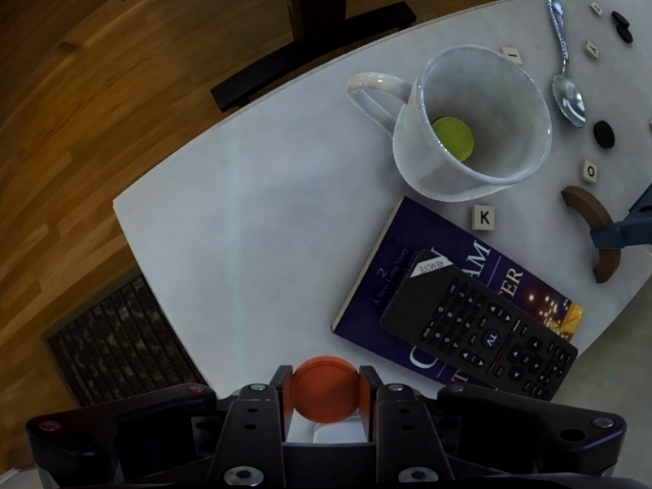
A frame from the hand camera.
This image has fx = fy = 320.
[request] Find out if the metal utensil at (x=575, y=104) is farther than 44 centimeters from the camera
A) No
B) Yes
[reply] A) No
[request] Find out if the white mug at (x=471, y=81) is farther than 10 centimeters from the camera
A) Yes
B) No
[reply] A) Yes
[request] Find out if the black remote at (x=428, y=312) is farther than 10 centimeters from the camera
A) Yes
B) No
[reply] A) Yes
